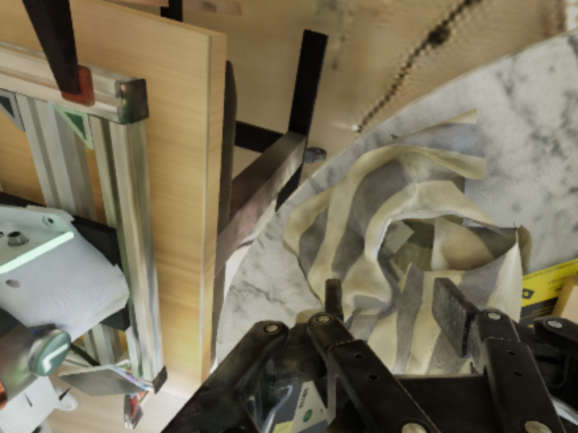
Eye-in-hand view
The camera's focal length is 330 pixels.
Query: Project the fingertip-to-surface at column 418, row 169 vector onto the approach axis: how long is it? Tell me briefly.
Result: Around 5.6 centimeters to go.
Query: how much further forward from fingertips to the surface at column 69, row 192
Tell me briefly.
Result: 21.4 centimeters forward.
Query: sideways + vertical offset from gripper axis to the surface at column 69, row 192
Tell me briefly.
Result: It's 31.7 centimeters to the left and 2.1 centimeters up.
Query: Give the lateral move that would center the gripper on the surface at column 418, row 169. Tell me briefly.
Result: It comes to 2.8 centimeters to the right.
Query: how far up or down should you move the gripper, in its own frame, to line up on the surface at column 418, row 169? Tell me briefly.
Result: Looks like 5.9 centimeters up.
